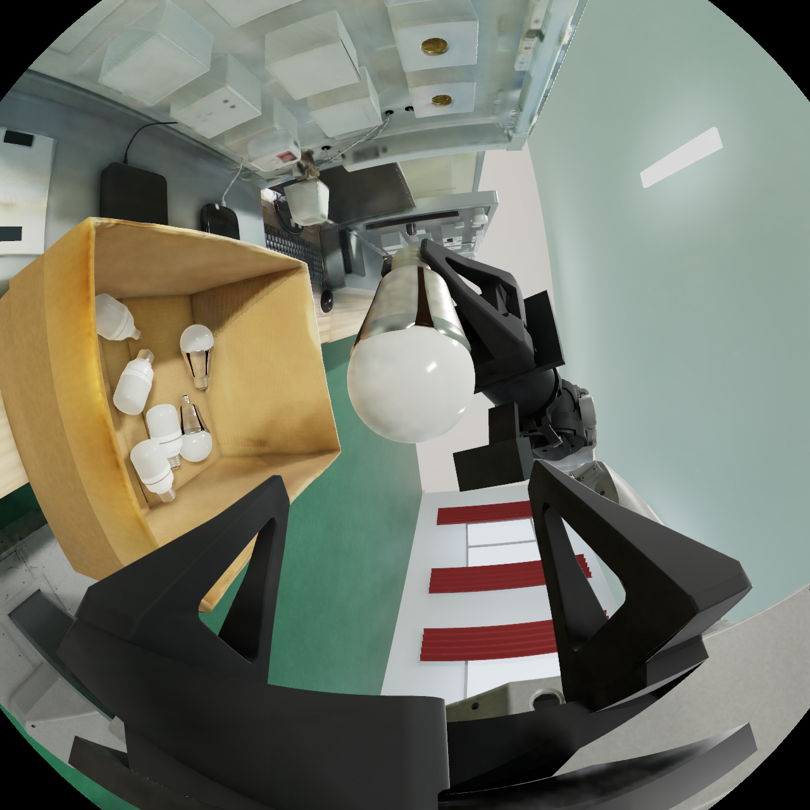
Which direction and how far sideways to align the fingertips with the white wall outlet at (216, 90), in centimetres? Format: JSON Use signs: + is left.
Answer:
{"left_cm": 21}
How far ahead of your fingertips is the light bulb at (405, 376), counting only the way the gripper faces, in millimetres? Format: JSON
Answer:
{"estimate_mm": 35}
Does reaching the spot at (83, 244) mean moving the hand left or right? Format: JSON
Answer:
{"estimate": "left"}
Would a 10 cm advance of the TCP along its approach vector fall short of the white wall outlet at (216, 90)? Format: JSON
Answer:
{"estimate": true}
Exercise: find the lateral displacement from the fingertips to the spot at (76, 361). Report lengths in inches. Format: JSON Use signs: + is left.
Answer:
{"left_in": 8}
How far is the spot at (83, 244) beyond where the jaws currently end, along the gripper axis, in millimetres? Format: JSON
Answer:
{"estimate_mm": 89}
